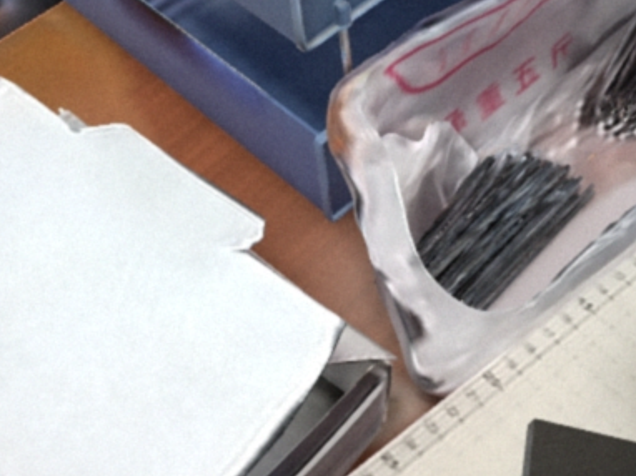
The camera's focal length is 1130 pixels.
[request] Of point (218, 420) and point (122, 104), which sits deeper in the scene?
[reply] Point (122, 104)
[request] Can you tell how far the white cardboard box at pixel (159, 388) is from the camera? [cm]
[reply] 39.8 cm
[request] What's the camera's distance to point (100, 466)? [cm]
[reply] 39.0 cm
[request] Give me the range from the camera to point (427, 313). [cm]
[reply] 43.4 cm
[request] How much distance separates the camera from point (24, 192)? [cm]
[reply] 44.8 cm
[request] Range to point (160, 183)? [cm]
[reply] 44.3 cm
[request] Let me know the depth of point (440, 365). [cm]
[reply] 44.0 cm
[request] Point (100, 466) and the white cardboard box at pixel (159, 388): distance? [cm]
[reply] 3.3 cm
